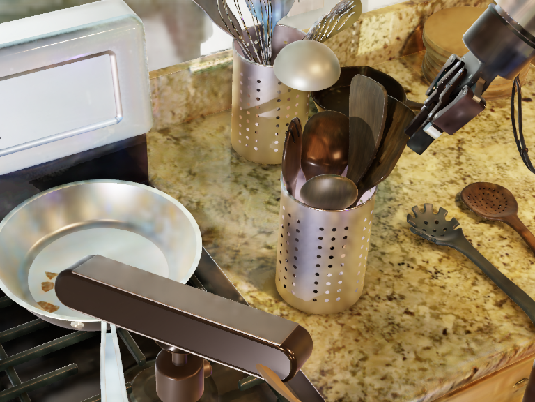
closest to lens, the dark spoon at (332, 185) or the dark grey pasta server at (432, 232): The dark spoon
